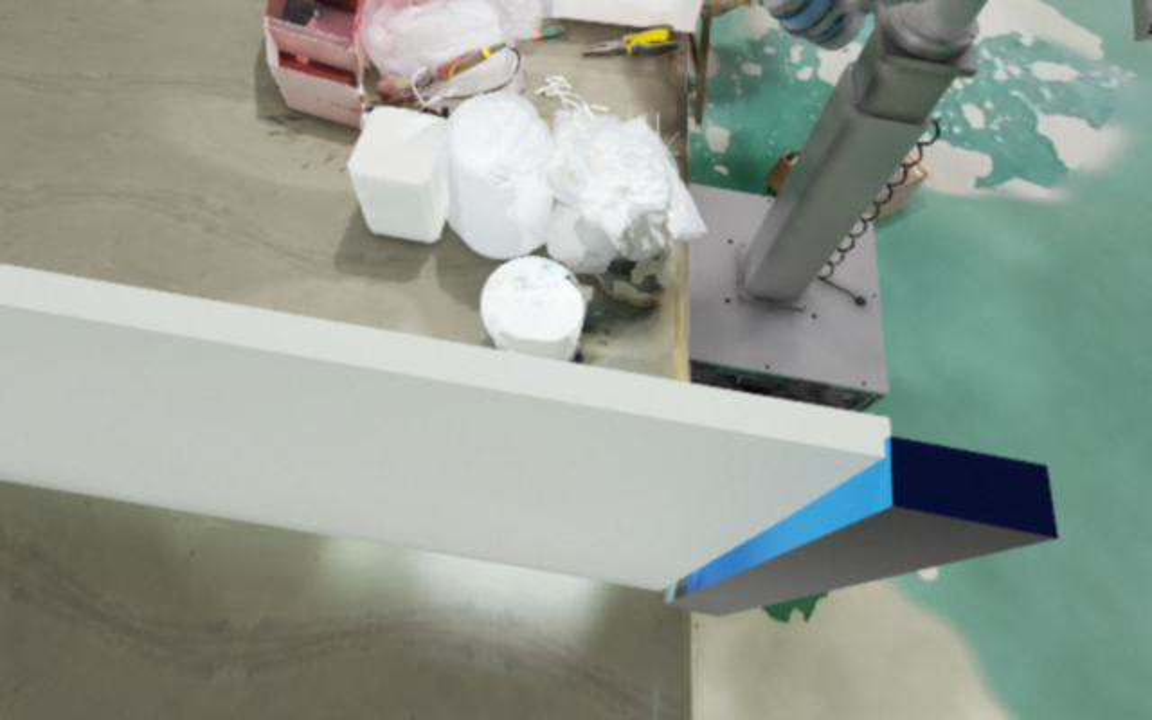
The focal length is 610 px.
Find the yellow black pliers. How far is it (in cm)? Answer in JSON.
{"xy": [638, 40], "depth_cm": 119.4}
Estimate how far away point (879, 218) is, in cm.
209.4
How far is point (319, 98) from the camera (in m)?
1.003
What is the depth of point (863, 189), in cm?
116.5
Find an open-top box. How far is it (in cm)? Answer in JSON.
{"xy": [297, 76], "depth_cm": 97.4}
